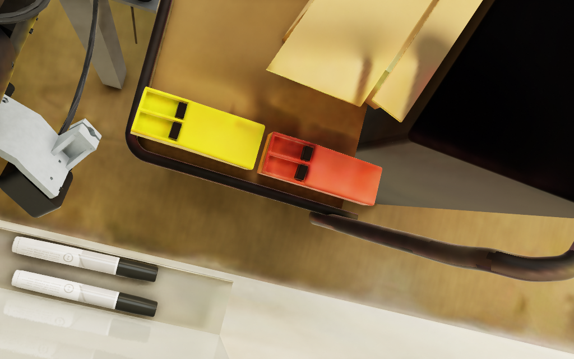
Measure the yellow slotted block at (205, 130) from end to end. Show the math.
Real size ≈ 13.6 cm
Edge pixels: (137, 109), (258, 147)
Apparent size = √((258 - 137)² + (147 - 109)²) = 127 px
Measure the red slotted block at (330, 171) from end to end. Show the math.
Real size ≈ 13.9 cm
Edge pixels: (262, 151), (378, 186)
Apparent size = √((378 - 262)² + (186 - 151)²) = 121 px
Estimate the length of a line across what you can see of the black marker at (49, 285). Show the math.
Real size ≈ 10.0 cm
Edge pixels: (12, 277), (117, 300)
Apparent size = √((117 - 12)² + (300 - 277)²) = 107 px
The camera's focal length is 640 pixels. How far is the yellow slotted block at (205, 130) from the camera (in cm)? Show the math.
Depth = focal length × real size / apparent size = 640 × 13.6 / 127 = 68.5 cm
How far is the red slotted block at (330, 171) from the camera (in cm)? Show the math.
Depth = focal length × real size / apparent size = 640 × 13.9 / 121 = 73.5 cm
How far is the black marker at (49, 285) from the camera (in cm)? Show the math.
Depth = focal length × real size / apparent size = 640 × 10.0 / 107 = 59.8 cm
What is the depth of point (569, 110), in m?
0.706
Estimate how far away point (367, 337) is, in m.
1.032
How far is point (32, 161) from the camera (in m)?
0.452
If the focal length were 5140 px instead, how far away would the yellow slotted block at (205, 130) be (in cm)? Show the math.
Depth = focal length × real size / apparent size = 5140 × 13.6 / 127 = 550.4 cm
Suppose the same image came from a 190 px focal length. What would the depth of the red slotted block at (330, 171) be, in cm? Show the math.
Depth = focal length × real size / apparent size = 190 × 13.9 / 121 = 21.8 cm
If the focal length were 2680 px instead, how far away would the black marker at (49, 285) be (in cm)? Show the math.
Depth = focal length × real size / apparent size = 2680 × 10.0 / 107 = 250.5 cm
